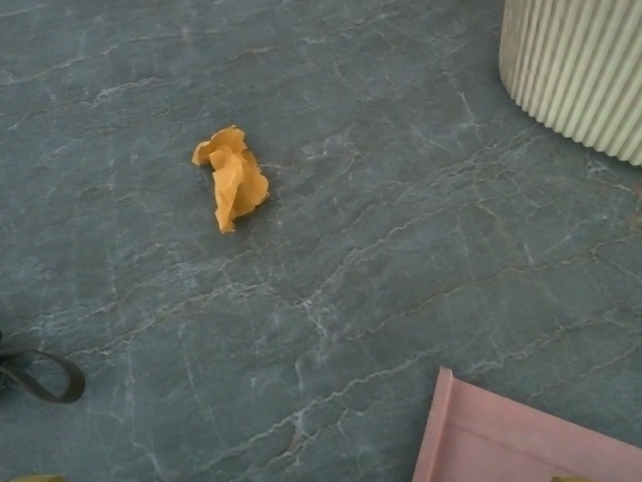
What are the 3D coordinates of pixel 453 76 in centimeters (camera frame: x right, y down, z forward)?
(7.0, -8.7, 24.9)

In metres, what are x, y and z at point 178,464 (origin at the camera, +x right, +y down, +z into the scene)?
(-0.051, 0.080, 0.180)

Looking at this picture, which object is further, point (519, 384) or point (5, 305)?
point (5, 305)

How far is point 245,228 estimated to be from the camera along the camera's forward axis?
0.223 m

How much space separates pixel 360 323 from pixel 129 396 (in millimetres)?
94

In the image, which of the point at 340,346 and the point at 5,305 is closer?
the point at 340,346

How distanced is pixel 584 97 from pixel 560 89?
0.011 m

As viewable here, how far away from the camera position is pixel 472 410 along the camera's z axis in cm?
16.9

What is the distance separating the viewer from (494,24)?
0.264 meters

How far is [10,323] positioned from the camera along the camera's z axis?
0.218 meters

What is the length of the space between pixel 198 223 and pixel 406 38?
0.510 feet

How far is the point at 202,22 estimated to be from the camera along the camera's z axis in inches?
11.84

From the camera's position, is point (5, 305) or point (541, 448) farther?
point (5, 305)

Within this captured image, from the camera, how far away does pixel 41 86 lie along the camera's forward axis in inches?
11.50

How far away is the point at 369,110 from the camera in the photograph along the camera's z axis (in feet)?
0.808

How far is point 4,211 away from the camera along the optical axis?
24.9cm

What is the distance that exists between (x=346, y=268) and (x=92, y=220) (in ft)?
0.417
